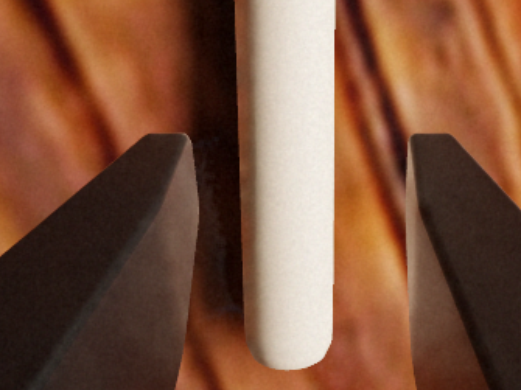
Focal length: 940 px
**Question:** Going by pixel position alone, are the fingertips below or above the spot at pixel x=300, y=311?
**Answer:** above

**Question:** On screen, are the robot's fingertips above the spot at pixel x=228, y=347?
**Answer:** yes

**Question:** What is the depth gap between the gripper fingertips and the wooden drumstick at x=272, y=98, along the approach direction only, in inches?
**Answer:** 1.5 inches

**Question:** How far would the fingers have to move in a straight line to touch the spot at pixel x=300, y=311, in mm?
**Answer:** 56 millimetres

